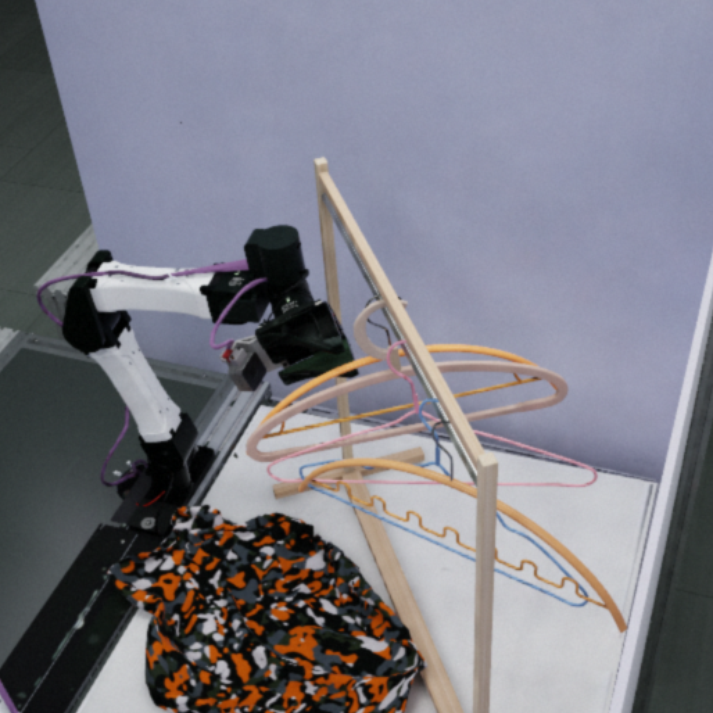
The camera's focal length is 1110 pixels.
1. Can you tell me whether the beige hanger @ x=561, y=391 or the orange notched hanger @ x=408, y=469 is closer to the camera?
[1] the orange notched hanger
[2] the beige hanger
[1]
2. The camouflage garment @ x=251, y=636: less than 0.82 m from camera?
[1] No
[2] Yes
[1]
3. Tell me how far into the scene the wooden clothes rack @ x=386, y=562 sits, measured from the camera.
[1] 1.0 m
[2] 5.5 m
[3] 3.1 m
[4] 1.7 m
[4]
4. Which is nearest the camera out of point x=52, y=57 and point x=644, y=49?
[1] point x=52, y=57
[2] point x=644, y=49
[2]
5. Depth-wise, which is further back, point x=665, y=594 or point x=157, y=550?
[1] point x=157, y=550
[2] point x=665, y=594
[2]
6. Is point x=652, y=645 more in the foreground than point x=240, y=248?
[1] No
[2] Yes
[1]
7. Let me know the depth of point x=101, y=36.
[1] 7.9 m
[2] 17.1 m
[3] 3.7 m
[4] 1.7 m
[4]
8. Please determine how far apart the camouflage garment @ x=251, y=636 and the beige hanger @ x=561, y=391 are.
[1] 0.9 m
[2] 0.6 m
[2]
